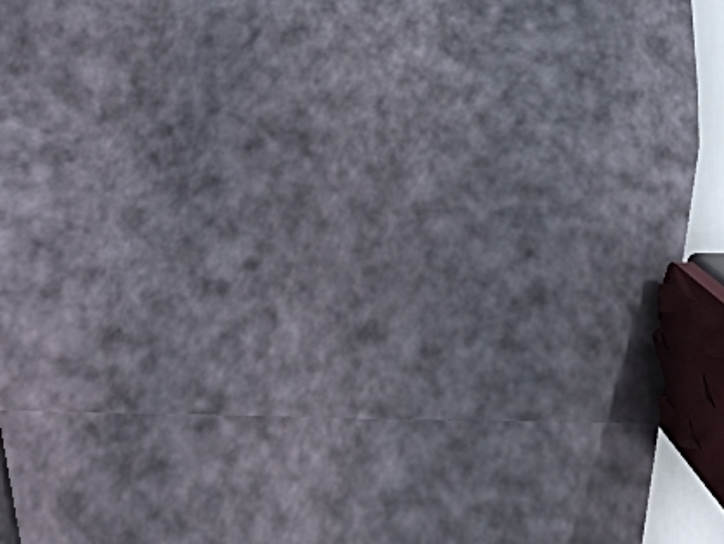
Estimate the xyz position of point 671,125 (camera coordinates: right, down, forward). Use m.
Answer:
(0.035, -0.017, 0.079)

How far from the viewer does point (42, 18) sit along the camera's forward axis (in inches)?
2.92

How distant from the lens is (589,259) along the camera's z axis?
73 mm

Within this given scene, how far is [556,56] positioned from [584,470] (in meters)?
0.046

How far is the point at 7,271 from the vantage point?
0.067 metres

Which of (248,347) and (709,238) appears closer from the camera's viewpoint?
(248,347)

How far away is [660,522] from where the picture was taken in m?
0.086

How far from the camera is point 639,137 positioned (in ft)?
0.253

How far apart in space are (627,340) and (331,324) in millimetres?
31

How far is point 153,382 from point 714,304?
0.055 metres

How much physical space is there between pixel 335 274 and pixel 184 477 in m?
0.026

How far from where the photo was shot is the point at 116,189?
74 millimetres

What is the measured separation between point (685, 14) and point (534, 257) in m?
0.037

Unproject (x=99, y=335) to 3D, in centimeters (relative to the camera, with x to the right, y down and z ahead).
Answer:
(-2.8, 0.7, 6.9)

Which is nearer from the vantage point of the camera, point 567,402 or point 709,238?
point 567,402

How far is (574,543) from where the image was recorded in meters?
0.066

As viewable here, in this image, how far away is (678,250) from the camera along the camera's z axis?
7.5 centimetres

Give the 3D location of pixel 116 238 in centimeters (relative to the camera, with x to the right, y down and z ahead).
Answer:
(-2.8, -0.4, 7.2)

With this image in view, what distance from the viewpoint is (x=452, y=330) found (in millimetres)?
72

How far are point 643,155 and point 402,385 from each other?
0.037 m
